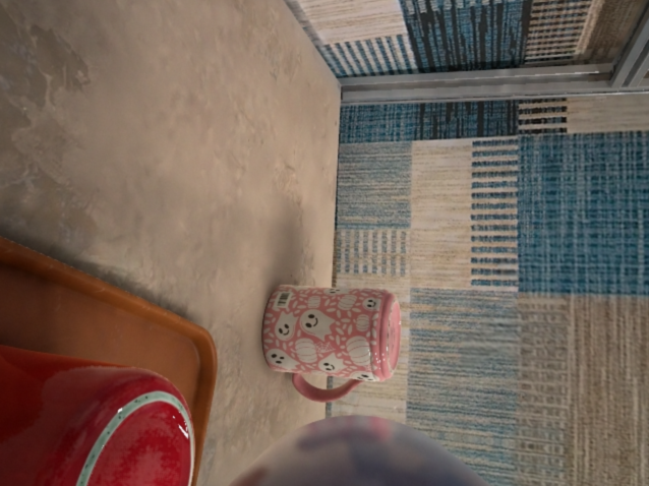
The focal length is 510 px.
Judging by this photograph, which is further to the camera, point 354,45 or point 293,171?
point 354,45

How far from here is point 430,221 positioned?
2.389ft

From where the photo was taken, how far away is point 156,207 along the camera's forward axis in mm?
333

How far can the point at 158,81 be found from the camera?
1.091 feet

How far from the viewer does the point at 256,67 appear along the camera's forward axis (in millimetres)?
471

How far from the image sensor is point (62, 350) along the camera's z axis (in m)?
0.257

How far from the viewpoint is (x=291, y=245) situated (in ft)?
1.834

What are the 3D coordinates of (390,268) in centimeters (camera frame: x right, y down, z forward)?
(9.4, 3.7, 73.8)

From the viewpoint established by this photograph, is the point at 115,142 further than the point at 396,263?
No

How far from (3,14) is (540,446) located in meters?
0.692

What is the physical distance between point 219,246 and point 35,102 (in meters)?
0.188

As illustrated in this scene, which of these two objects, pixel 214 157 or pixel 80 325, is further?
pixel 214 157

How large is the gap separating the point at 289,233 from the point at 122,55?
0.928ft

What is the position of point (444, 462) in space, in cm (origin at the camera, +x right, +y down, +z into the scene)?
(2.3, 4.3, 10.1)

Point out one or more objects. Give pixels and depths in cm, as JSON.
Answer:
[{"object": "pink mug", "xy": [337, 323], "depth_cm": 46.6}]

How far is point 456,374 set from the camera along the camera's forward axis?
0.692 meters

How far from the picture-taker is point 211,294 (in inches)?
15.74

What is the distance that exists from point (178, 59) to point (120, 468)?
0.272 m
